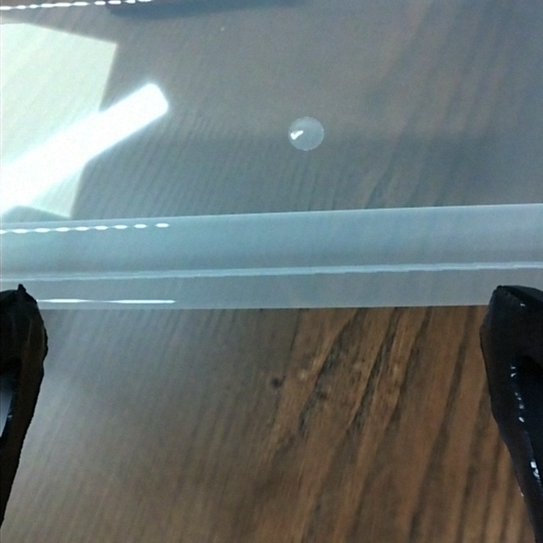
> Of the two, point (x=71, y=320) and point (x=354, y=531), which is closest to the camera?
point (x=354, y=531)
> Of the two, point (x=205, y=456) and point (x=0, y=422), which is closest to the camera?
point (x=0, y=422)
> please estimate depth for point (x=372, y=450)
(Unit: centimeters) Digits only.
18.1
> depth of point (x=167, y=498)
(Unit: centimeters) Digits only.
17.6
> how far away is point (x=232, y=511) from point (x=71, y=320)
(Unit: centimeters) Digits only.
9.5
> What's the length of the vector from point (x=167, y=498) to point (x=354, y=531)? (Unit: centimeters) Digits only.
6.5
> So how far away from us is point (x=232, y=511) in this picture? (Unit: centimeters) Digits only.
17.4
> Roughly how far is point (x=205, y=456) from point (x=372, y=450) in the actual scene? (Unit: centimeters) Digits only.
6.0
